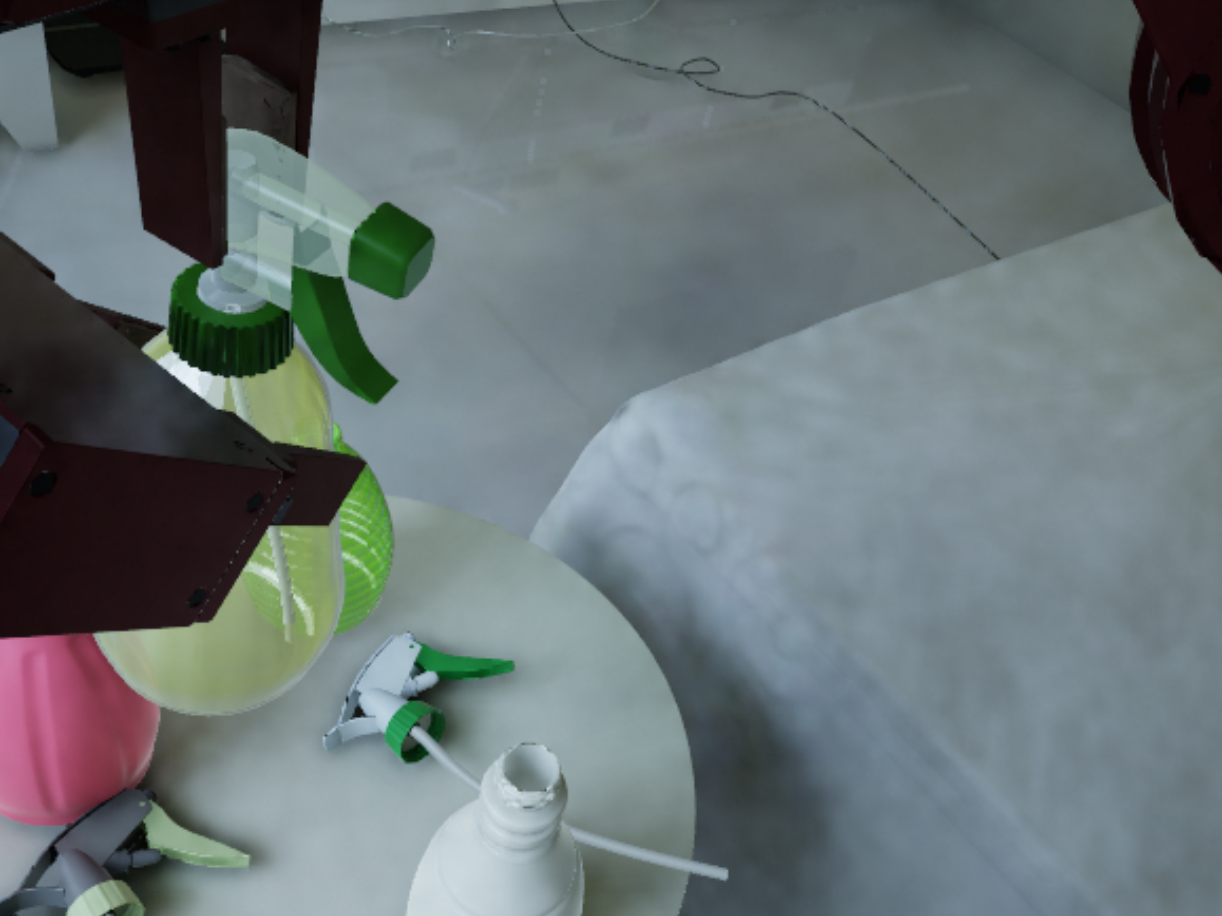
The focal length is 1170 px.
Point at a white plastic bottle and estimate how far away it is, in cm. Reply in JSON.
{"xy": [473, 891], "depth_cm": 48.3}
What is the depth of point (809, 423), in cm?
90.3
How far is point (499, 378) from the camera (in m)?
1.512
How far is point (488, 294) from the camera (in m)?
1.638
